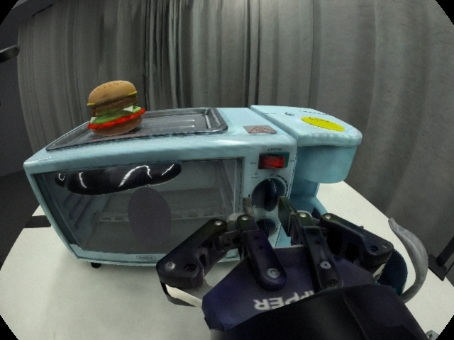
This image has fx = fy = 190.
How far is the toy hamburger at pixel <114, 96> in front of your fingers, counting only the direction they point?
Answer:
The toy hamburger at pixel <114, 96>: 1.2 inches.
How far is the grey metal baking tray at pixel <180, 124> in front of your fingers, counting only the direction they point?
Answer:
The grey metal baking tray at pixel <180, 124>: 3.4 inches.
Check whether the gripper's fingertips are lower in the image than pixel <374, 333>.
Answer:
No.
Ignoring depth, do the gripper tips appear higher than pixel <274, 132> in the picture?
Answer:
No.
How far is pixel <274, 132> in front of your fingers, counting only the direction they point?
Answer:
Pixel <274, 132>: 1.1 inches.
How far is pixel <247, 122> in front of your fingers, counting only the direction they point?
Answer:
Pixel <247, 122>: 2.7 inches.
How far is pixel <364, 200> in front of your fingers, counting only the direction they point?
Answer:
Pixel <364, 200>: 8.4 inches.
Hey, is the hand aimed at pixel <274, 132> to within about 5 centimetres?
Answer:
No.
